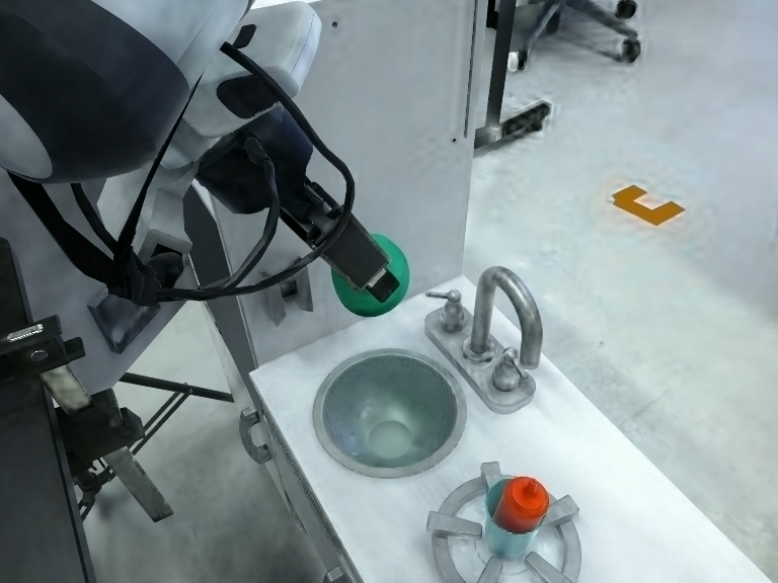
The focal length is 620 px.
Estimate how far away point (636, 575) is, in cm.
54.1
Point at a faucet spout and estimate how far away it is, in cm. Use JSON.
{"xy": [498, 279], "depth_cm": 57.6}
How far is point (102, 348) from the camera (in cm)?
76.0
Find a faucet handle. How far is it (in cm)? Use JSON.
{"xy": [508, 377], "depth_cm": 64.7}
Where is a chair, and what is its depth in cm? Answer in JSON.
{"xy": [522, 57], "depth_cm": 213.3}
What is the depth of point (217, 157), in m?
0.371
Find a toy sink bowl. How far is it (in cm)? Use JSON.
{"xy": [372, 401], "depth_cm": 73.2}
